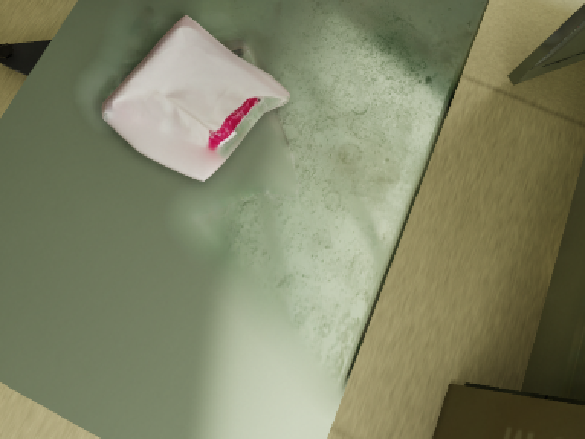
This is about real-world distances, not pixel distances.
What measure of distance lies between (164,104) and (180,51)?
0.157 m

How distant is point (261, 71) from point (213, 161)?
278mm

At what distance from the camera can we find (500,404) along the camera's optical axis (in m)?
2.086

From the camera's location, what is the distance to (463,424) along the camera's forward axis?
7.150 feet

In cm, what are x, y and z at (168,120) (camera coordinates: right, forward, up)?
(-29.8, 143.1, 24.0)

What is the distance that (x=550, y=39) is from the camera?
2376 millimetres

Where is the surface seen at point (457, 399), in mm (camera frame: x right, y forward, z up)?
(526, 2258, -588)

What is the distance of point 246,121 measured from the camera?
1.471 meters

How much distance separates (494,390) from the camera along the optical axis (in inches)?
87.01

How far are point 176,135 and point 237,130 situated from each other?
0.148 m

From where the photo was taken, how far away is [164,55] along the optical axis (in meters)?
1.478

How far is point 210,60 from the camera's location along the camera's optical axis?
1.494 m

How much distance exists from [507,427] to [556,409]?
17.3 cm

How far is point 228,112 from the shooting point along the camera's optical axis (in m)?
1.464

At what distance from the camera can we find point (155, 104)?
143.5 centimetres

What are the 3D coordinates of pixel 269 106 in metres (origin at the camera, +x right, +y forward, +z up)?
(-0.059, 1.498, 0.280)
